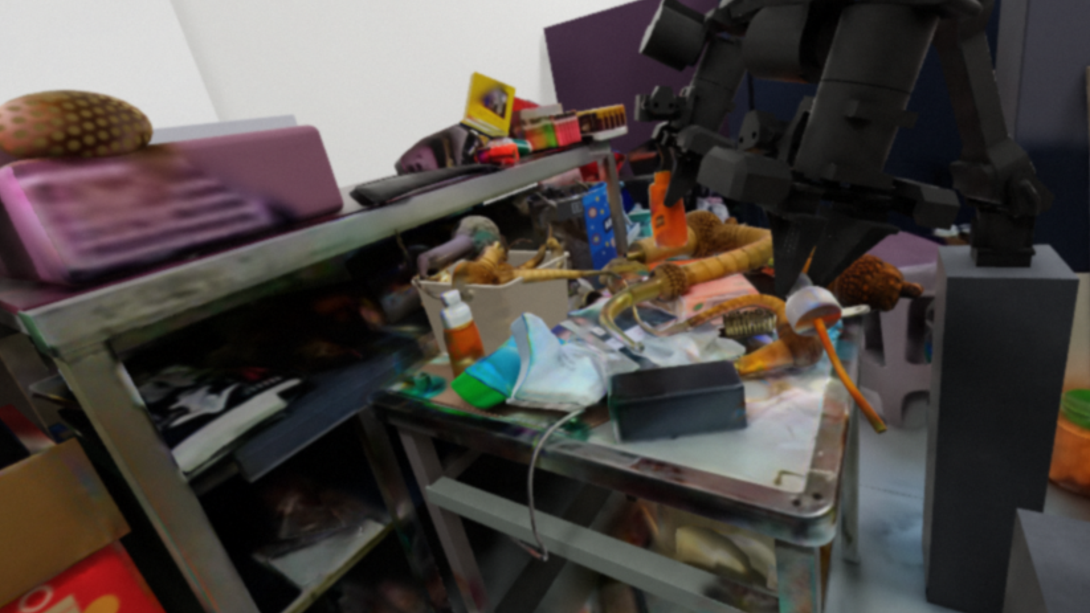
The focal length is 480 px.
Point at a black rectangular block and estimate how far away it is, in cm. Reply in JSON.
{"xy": [660, 415], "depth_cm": 46.8}
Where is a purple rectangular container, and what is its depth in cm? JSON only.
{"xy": [53, 236], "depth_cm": 43.2}
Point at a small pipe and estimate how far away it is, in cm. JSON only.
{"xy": [790, 342], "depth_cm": 53.4}
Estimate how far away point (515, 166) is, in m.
0.89
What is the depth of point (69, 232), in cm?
43.9
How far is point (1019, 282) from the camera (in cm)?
66.0
